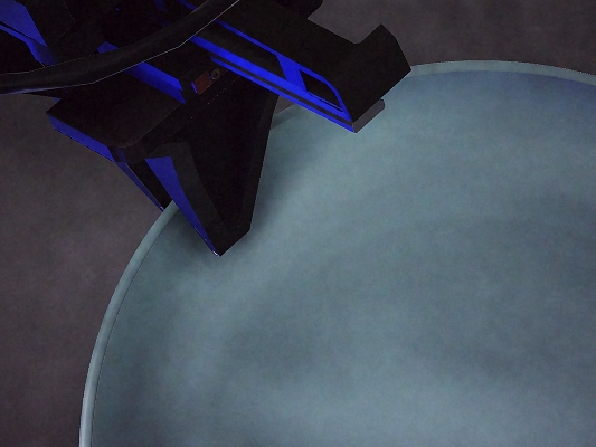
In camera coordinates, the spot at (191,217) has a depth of 51.0 cm.
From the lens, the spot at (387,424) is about 52.7 cm away.
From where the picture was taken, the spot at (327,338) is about 53.4 cm away.
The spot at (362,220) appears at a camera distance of 54.5 cm.
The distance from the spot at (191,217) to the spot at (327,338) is 4.9 cm.
